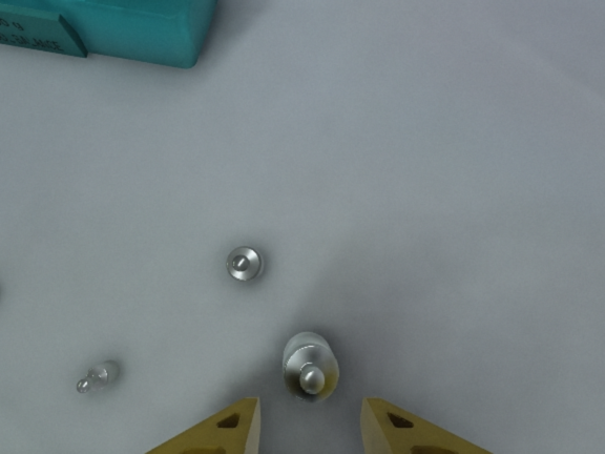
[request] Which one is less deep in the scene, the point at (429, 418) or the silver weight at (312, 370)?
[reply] The silver weight at (312, 370).
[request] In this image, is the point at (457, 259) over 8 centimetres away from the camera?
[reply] Yep.
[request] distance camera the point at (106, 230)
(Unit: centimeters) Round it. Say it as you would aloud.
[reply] Twelve centimetres.
